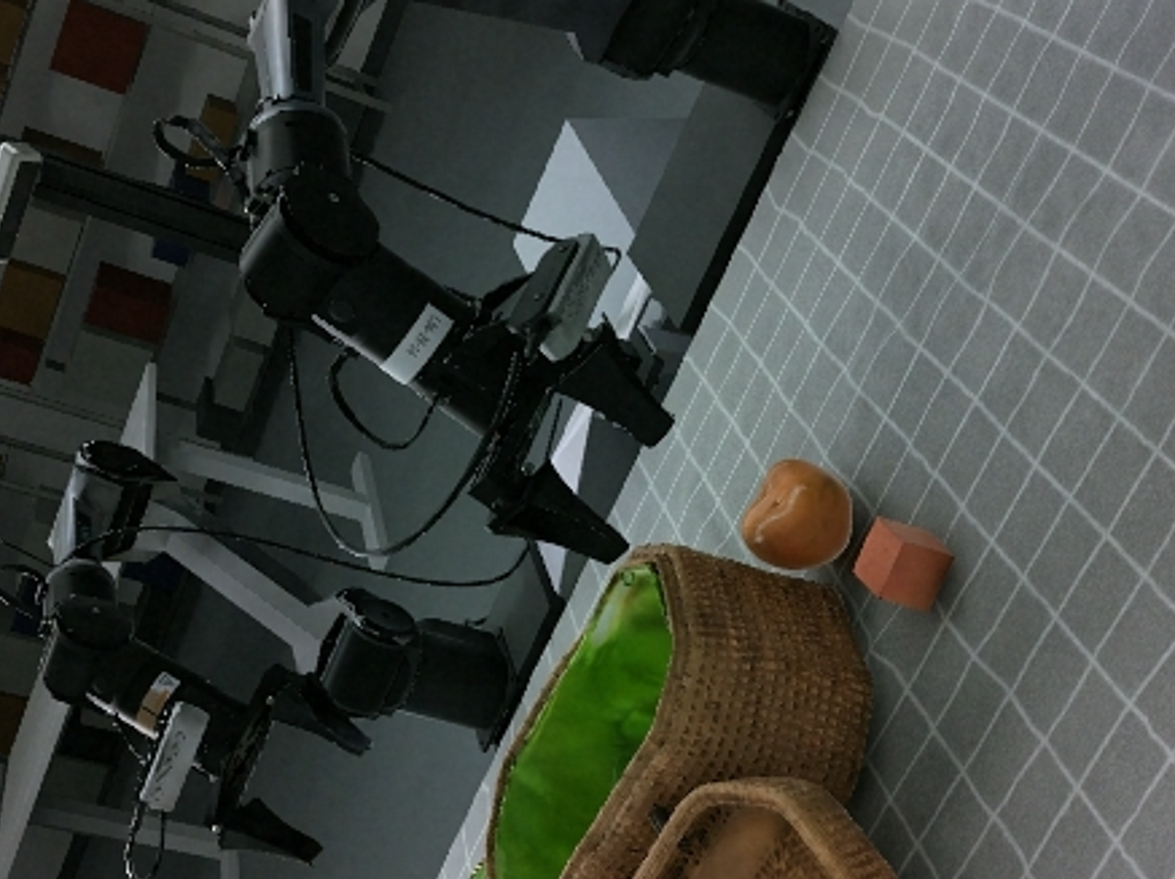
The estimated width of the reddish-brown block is 0.048 meters.
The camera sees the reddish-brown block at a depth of 0.930 meters.
